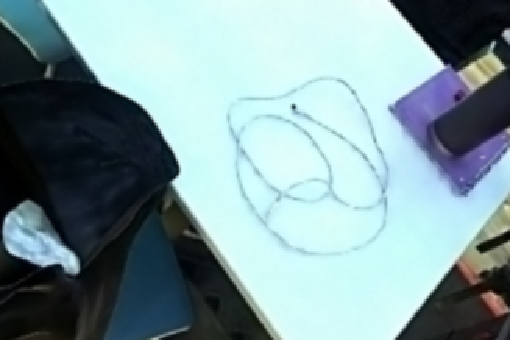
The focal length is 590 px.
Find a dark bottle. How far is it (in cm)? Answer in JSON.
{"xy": [504, 91], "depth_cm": 97.1}
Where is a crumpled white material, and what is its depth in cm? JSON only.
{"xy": [13, 255], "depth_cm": 58.4}
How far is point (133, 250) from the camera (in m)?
0.985
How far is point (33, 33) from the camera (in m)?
1.128
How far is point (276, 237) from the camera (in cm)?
82.3
